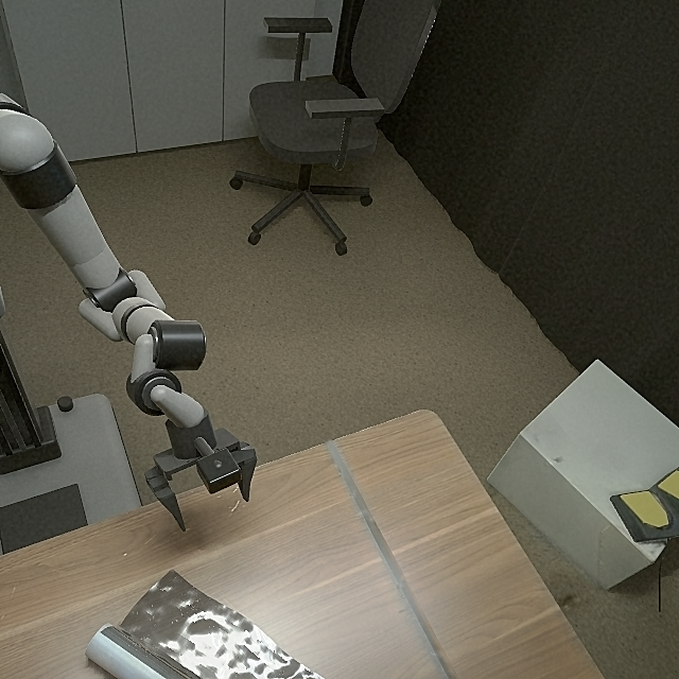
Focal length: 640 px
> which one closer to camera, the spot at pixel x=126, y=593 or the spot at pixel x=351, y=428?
That would be the spot at pixel x=126, y=593.
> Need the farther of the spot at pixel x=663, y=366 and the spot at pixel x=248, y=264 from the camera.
The spot at pixel x=248, y=264 sits farther back.
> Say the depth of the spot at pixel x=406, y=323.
It's about 2.51 metres away.
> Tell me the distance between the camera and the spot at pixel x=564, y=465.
Roughly 1.84 metres.
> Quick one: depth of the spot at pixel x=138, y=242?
2.56 metres from the camera.
